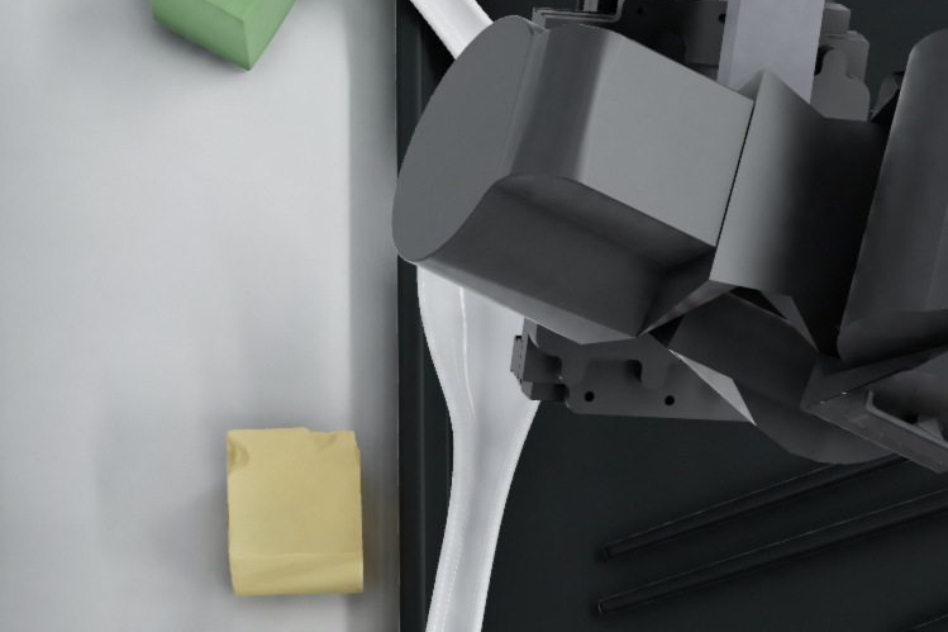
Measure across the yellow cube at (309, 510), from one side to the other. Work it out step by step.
Real size ≈ 3.3 cm
Edges: (228, 512), (360, 509)
Size in the image = √((360 - 228)² + (512 - 509)²) = 132 px
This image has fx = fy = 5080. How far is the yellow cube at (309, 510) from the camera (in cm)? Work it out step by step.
Distance = focal length · real size / size in the image = 5080 · 3.3 / 132 = 127.0 cm
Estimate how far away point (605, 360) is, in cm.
119.0
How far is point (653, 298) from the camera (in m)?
1.068
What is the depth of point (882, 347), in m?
1.033
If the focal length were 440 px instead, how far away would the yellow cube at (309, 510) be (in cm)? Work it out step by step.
Distance = focal length · real size / size in the image = 440 · 3.3 / 132 = 11.0 cm
